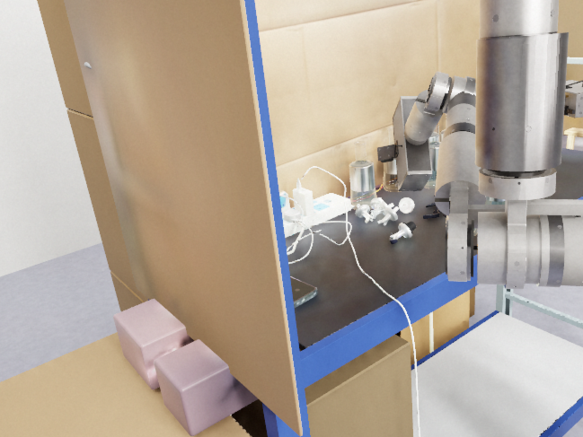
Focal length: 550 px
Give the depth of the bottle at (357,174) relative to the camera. 1.24 m
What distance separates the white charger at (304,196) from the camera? 1.17 m
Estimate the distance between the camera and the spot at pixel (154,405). 0.90 m
